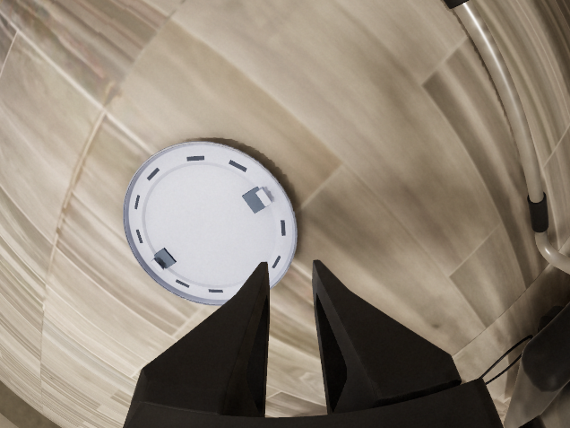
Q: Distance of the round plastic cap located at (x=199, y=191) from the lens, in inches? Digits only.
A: 5.8
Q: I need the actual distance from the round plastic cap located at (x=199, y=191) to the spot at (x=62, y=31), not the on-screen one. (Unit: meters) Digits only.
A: 0.157
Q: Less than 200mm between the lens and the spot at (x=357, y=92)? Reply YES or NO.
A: YES
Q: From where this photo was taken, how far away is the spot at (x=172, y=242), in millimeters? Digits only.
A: 160
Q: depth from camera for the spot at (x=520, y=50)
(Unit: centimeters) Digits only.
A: 10.9
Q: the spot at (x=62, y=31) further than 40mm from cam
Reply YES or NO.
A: YES
